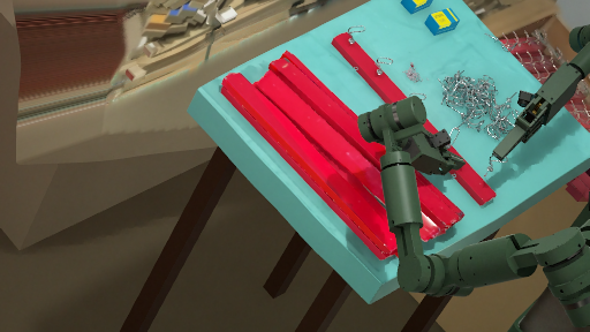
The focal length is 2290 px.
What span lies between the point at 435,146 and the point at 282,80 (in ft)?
1.078

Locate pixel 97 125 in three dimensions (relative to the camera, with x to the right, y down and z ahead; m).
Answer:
(-0.414, -0.086, 4.809)

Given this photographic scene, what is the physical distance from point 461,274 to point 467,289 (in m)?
0.122

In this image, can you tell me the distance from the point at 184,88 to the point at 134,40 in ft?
0.690

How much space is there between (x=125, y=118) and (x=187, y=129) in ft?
0.634

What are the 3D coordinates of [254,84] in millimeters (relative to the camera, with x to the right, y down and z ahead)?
(-79, -157, 4442)

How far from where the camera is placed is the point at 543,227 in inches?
206.81

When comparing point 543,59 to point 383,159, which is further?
point 543,59

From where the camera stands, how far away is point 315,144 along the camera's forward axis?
14.433ft

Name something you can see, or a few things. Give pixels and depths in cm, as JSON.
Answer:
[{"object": "blue yellow box", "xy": [446, 23], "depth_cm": 473.4}, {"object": "red strip", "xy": [285, 102], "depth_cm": 441.2}]

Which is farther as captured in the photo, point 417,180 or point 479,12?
point 479,12

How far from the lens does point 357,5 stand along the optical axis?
522.7cm

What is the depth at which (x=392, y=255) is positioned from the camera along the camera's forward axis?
430.3 cm

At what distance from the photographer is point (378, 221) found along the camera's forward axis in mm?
4307

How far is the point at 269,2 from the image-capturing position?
495.2 centimetres

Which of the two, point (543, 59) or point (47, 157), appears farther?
point (543, 59)

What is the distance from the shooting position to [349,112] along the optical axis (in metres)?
4.436

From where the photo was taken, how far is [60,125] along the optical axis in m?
4.865
